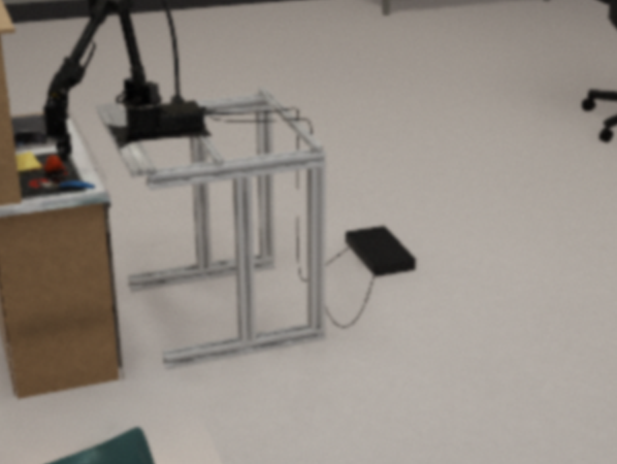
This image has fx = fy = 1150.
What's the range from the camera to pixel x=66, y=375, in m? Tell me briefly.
Pixel x=66, y=375 has a depth from the camera of 2.97 meters.
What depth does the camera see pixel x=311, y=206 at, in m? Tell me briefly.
The distance from the camera to pixel x=311, y=206 is 3.01 meters.
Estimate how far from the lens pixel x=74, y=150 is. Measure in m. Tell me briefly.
Relative to the camera, pixel x=74, y=150 sits at a depth of 3.06 meters.
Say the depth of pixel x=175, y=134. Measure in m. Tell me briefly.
From the lens, pixel x=175, y=134 is about 3.01 meters away.
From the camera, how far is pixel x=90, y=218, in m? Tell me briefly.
Along the camera's viewing axis, pixel x=90, y=218 is 2.81 meters out.
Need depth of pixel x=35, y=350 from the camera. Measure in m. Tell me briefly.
The camera sees pixel x=35, y=350 at a depth of 2.91 meters.
